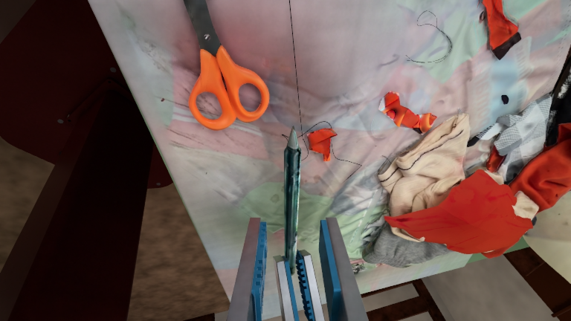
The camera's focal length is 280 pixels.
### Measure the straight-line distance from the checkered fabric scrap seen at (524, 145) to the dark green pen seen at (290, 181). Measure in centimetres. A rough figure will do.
38 centimeters.

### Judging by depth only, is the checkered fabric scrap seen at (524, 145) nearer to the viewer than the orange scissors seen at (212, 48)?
No.

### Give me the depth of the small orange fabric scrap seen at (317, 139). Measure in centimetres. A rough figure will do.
28 centimeters.

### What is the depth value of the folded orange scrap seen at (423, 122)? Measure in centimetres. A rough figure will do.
30 centimeters.

